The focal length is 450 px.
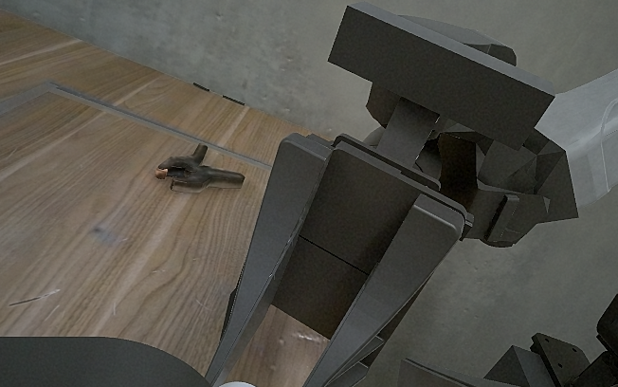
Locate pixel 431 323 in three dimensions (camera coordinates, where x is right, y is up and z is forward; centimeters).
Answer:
(30.0, -31.9, 111.5)

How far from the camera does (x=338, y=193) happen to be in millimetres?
197

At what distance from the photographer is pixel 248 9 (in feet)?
2.700

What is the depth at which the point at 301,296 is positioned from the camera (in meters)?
0.232

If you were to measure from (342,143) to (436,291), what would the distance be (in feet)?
3.128

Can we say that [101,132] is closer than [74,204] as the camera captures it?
No

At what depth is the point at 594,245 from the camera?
98.1 centimetres

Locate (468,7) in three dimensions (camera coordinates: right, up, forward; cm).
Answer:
(27.7, 32.4, 79.4)

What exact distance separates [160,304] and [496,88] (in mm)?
338

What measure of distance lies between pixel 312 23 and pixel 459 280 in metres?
0.653

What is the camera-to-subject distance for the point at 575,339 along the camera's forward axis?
3.602 feet

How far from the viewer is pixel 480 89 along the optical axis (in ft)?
0.603

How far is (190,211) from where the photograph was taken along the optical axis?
1.768 ft

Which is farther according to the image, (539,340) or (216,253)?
(539,340)

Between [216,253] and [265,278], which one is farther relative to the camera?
[216,253]

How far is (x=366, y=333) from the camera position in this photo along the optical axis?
178mm

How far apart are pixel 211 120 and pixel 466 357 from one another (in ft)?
2.847
